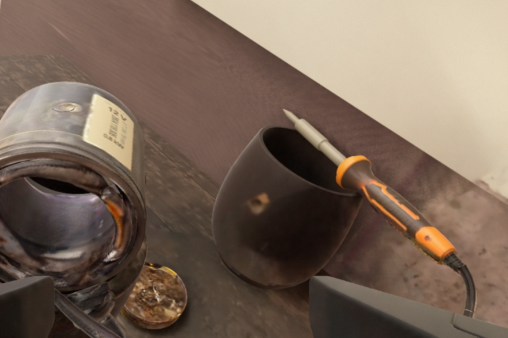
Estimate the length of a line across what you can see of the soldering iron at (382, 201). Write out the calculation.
True size ≈ 22.8 cm
Endpoints: (300, 119), (451, 270)
Apparent size = √((451 − 300)² + (270 − 119)²) = 214 px
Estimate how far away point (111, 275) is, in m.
0.211
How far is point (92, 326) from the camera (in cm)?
17.2
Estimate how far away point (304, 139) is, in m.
0.526
